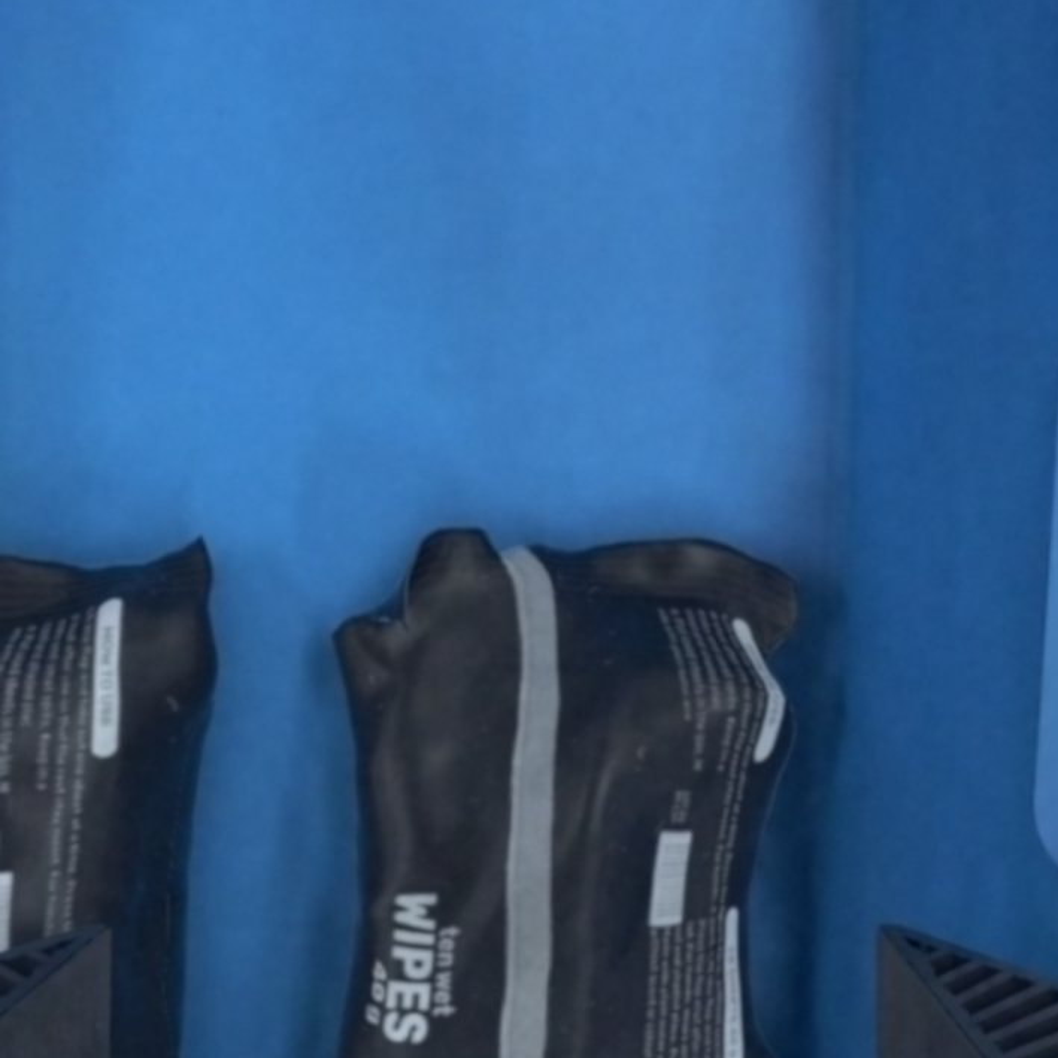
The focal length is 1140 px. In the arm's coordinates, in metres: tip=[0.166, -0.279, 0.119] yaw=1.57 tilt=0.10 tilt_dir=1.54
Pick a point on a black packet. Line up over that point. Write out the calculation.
Black packet: pixel (543, 882)
Spot straight below the gripper: (494, 903)
Offset right in the image ≈ 0.007 m
Offset up in the image ≈ 0.003 m
Image right, in the arm's axes = (cos(yaw), sin(yaw)) = (cos(1.57), sin(1.57)) = (0.001, 1.000)
Image up, in the arm's axes = (-sin(yaw), cos(yaw)) = (-1.000, 0.001)
Move = offset right × image right + offset up × image up = 0.007 × (0.001, 1.000) + 0.003 × (-1.000, 0.001) = (-0.003, 0.007) m
New position = tip + move = (0.166, -0.279) + (-0.003, 0.007) = (0.163, -0.272) m
Length of the move = √((-0.003)² + 0.007²) = 0.008 m
Lined up already (within 0.02 m)? 0.008 < 0.02, so yes
